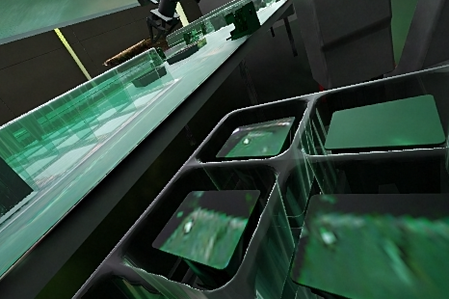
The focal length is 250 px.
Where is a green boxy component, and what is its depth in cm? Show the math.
Position in the image: (241, 17)
Opposite edges: (238, 9), (247, 34)
Size in the image = √((247 - 238)² + (34 - 9)²) = 27 px
Actual size ≈ 5.6 cm
Distance from the camera = focal length × actual size / size in the image = 250 × 5.6 / 27 = 51.9 cm
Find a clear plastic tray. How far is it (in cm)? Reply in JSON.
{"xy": [4, 188], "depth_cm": 21.1}
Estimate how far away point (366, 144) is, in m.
0.150
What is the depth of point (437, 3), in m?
0.577
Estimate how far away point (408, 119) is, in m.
0.152
